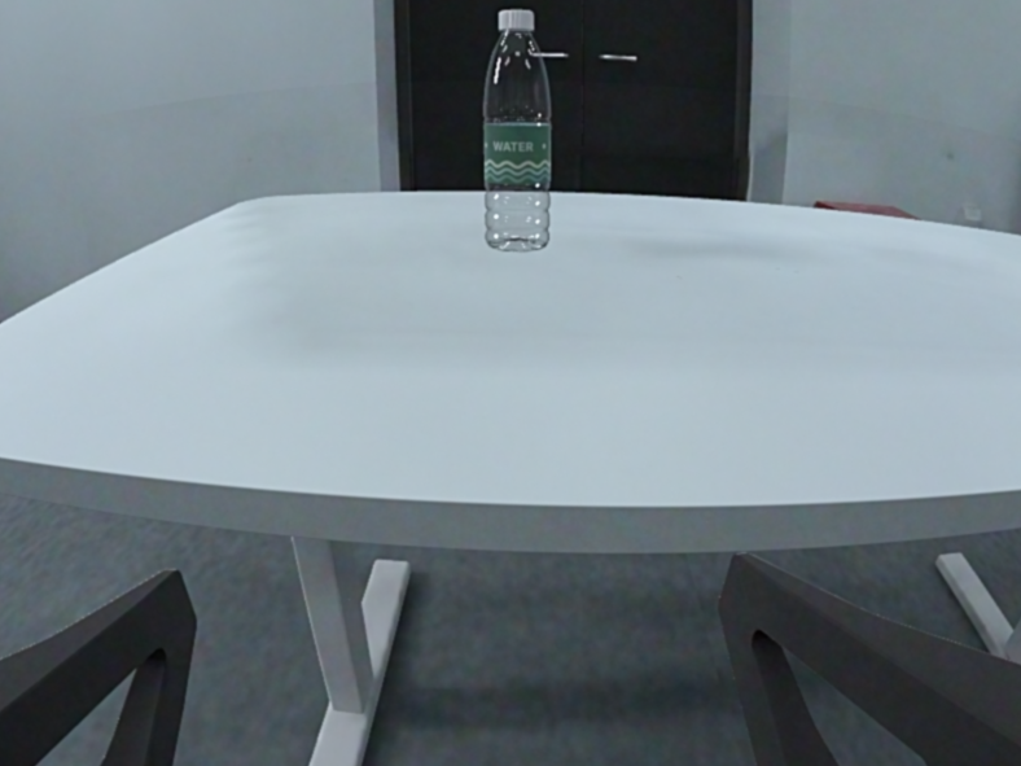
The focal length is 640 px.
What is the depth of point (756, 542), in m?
0.240
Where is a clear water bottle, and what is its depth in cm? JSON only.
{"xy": [504, 109], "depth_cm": 53.8}
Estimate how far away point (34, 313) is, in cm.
48.4
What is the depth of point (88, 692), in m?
0.069
